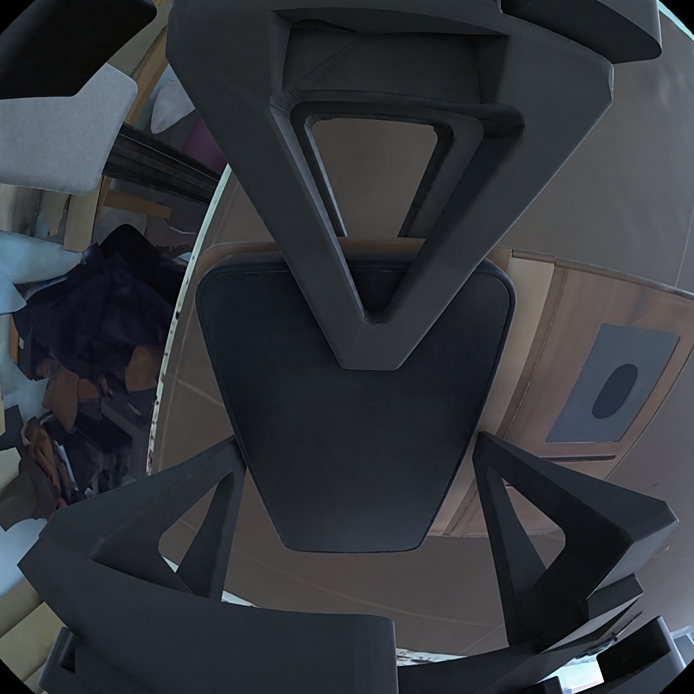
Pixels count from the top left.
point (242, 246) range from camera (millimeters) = 74
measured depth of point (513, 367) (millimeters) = 94
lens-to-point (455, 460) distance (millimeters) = 106
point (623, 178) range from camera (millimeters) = 249
